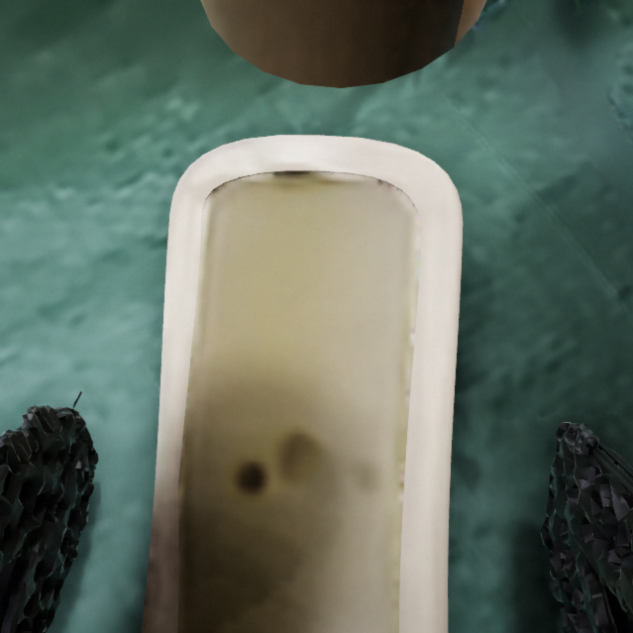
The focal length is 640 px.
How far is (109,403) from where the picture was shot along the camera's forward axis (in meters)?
0.117

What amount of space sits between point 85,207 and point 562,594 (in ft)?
0.359

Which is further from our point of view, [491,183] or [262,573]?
[491,183]

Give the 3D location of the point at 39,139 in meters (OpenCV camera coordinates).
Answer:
(-0.057, -0.037, 0.133)

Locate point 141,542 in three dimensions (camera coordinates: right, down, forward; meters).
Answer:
(-0.029, 0.037, 0.106)

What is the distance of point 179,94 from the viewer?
13.4 cm

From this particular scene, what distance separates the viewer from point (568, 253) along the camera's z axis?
12.2cm

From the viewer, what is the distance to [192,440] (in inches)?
3.84

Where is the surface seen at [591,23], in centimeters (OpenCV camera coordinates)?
(5.8, -6.2, 13.5)

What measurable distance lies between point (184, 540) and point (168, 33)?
0.320 feet

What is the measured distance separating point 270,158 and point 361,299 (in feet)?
0.098

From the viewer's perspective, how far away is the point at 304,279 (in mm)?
107

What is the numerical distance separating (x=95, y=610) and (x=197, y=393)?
0.038m

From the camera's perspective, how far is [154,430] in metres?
0.115

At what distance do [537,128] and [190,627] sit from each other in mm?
113

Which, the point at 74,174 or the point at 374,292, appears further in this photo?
the point at 74,174

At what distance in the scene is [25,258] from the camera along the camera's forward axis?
0.126 m

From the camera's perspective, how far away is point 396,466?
0.097 metres

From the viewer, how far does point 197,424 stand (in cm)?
9.9
